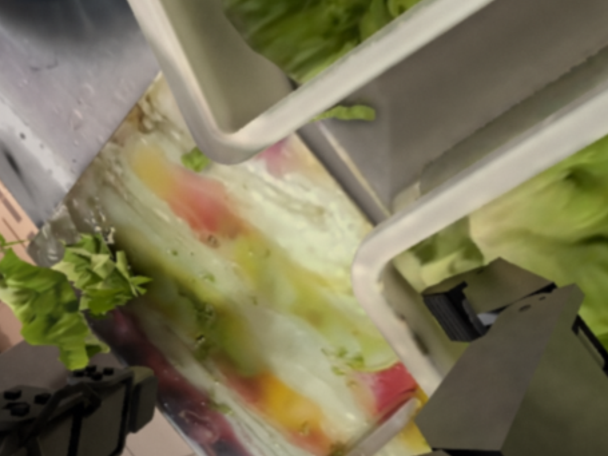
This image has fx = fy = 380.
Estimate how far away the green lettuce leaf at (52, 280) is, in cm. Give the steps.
Physical size: about 9.4 cm
Edge pixels: (4, 248), (109, 317)
Size in the image = sqrt((109 - 4)^2 + (317 - 248)^2) = 126 px
Depth = focal length * physical size / size in the image = 380 * 9.4 / 126 = 28.3 cm
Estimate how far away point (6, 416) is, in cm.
9.1
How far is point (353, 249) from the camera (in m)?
0.271
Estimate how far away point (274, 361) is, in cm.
32.9
